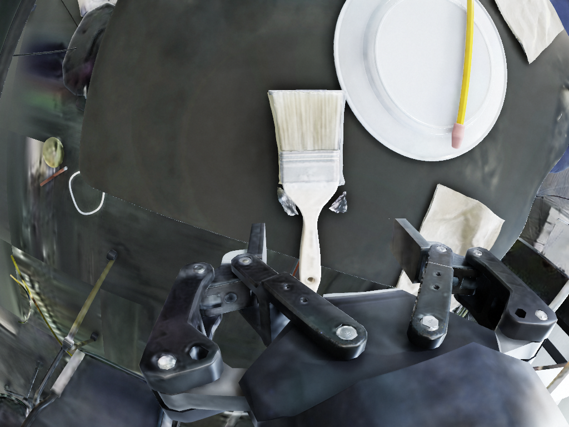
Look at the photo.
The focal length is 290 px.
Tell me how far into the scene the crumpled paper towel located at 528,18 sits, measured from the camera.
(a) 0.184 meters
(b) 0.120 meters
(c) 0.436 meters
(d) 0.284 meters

(a)

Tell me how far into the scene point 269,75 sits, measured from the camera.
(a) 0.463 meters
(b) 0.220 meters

(b)

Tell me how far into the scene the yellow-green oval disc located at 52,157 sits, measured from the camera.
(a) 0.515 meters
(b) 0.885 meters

(b)

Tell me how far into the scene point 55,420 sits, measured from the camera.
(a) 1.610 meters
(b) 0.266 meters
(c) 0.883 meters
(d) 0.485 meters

(d)

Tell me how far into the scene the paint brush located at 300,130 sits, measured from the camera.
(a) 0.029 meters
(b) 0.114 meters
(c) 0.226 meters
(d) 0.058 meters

(c)

